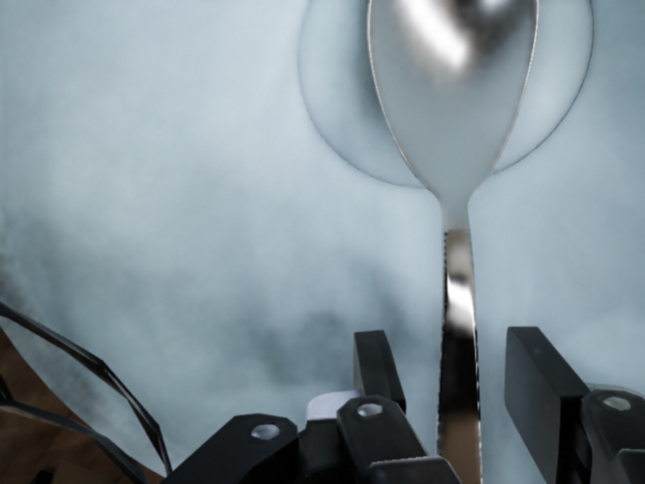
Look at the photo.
* **the surface at 101,155 to the spoon at 437,67 straight line (cm):** 8
* **the spoon at 437,67 observed depth (cm):** 17
* **farther of the surface at 101,155 and the surface at 521,10:** surface at 521,10
* **range to the surface at 419,194 (cm):** 20
* **the surface at 558,336 vs the surface at 65,268 depth delta (cm):** 5
* **camera range to the surface at 387,236 (cm):** 20
* **depth at the surface at 28,434 (cm):** 158
* **distance from the surface at 28,434 to the surface at 558,336 (cm):** 163
